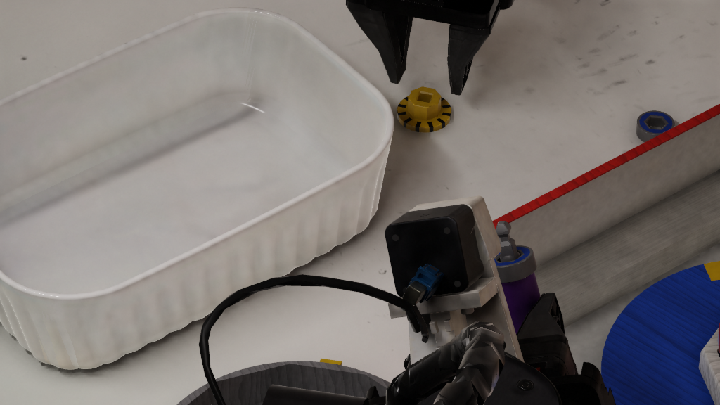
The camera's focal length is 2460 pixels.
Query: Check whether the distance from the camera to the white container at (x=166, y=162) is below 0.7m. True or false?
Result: false
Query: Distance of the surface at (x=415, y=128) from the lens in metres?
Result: 1.4m
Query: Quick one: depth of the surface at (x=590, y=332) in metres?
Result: 1.3m
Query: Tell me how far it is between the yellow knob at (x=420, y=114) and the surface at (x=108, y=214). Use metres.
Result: 0.2m
